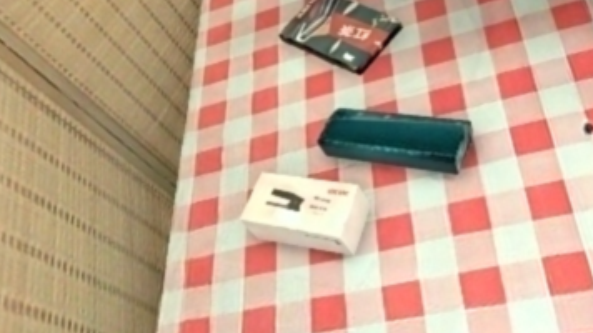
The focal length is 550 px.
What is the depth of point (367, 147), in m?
0.616
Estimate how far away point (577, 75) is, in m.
0.613
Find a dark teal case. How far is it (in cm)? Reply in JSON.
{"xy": [357, 139], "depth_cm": 62.4}
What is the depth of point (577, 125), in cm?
58.5
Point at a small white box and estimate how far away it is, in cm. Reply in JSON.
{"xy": [267, 210], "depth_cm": 60.1}
